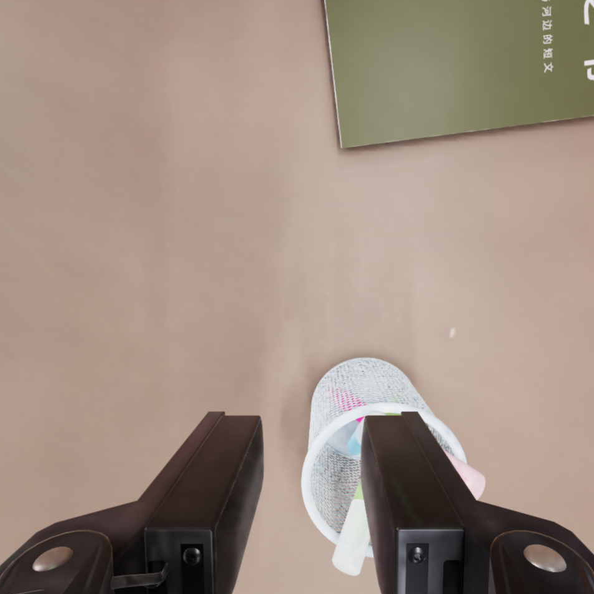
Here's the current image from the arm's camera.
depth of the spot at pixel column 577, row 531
~301 mm
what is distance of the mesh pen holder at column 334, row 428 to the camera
~197 mm
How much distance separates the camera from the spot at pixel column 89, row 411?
~310 mm
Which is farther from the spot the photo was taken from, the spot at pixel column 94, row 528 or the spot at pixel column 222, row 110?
the spot at pixel column 222, row 110
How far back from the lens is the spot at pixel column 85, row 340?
~302 mm
